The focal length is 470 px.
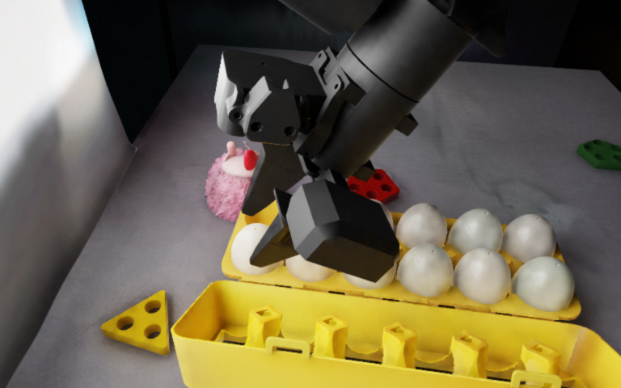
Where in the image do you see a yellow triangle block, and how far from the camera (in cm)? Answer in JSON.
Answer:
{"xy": [155, 319], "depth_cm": 34.5}

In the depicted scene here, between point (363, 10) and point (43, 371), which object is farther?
point (43, 371)

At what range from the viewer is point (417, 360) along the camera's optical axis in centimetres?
31.5

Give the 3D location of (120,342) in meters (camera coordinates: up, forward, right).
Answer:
(-0.107, 0.342, -0.138)

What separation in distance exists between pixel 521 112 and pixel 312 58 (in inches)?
12.19

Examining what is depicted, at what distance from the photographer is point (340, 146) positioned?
284mm

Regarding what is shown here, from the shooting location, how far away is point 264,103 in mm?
236

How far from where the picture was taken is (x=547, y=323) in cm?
33.3

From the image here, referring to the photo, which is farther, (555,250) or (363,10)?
(555,250)

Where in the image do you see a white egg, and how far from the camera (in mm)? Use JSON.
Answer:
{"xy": [426, 259], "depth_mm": 338}

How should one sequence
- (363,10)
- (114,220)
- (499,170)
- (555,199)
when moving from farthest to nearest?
(499,170) > (555,199) > (114,220) > (363,10)

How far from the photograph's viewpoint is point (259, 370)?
263mm

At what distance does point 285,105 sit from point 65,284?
0.855 ft

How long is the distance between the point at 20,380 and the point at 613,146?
2.011 ft

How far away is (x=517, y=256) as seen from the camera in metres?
0.375

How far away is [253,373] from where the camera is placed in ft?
0.866

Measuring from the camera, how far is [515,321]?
13.17 inches

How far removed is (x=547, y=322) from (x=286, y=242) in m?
0.194

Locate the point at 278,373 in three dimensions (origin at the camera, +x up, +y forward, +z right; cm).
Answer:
(-9.9, 26.2, -1.8)
